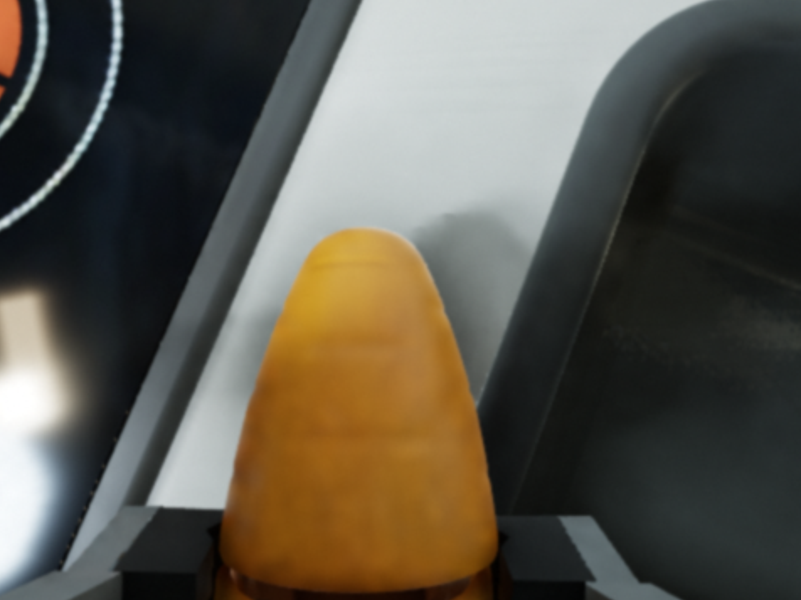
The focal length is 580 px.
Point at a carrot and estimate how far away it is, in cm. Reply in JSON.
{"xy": [366, 481], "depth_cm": 6.4}
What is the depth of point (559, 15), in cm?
12.0
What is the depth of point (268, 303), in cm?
11.4
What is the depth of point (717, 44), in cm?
11.5
